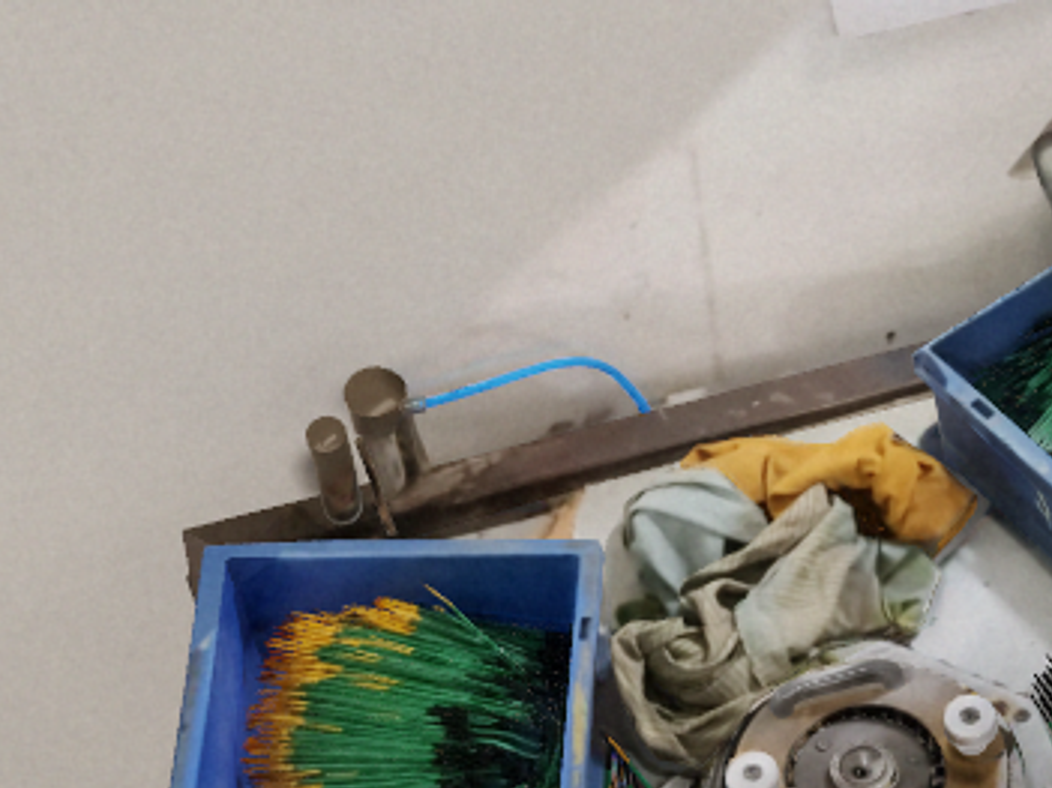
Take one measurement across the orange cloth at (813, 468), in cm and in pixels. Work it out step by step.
Real span ≈ 23.8 cm
Endpoints: (705, 443), (976, 507)
Span in the image = √((976 - 705)² + (507 - 443)²) = 278 px
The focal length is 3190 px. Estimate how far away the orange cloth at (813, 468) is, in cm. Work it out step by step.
Depth = focal length · real span / span in the image = 3190 · 23.8 / 278 = 273.1 cm
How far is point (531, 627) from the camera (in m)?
2.608
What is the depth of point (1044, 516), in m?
2.620
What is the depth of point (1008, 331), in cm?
268.8
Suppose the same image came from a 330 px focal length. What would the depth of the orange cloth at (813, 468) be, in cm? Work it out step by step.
Depth = focal length · real span / span in the image = 330 · 23.8 / 278 = 28.3 cm
